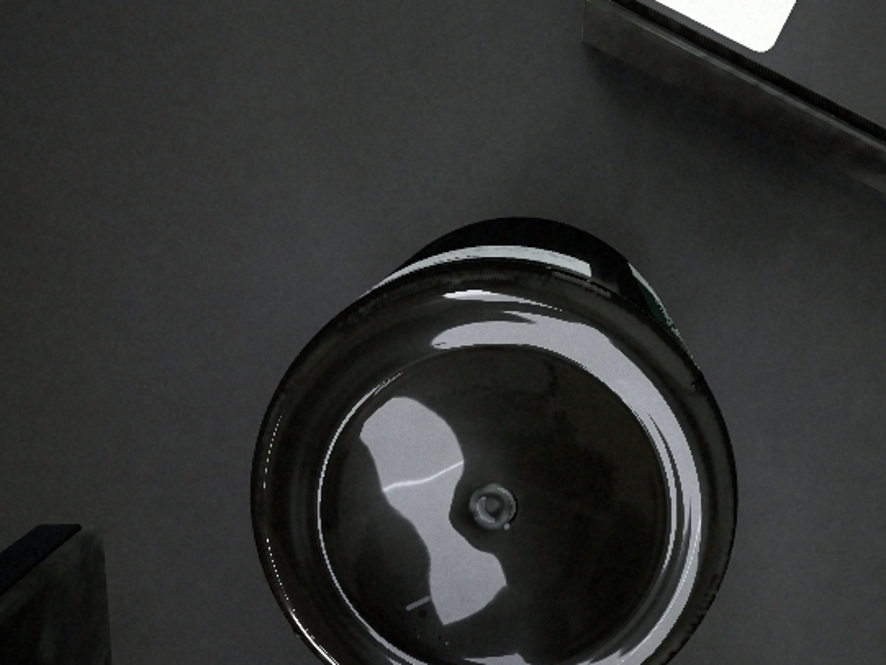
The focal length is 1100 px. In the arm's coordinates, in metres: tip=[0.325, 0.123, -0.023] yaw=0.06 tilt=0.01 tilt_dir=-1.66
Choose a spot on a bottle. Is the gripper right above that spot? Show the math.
Bottle: at (506, 531)
Spot straight below the gripper: (528, 535)
Gap right in the picture ≈ -0.003 m
Gap up in the picture ≈ 0.000 m
Picture right, in the arm's axes = (cos(yaw), sin(yaw)) = (cos(0.06), sin(0.06)) = (0.998, 0.060)
Picture up, in the arm's axes = (-sin(yaw), cos(yaw)) = (-0.060, 0.998)
Move = gap right × picture right + gap up × picture up = -0.003 × (0.998, 0.060) + 0.000 × (-0.060, 0.998) = (-0.003, 0.000) m
Goal = tip + move = (0.325, 0.123) + (-0.003, 0.000) = (0.322, 0.123) m
Length of the move = √((-0.003)² + 0.000²) = 0.003 m
Lined up (within 0.02 m)? 0.003 < 0.02, so yes
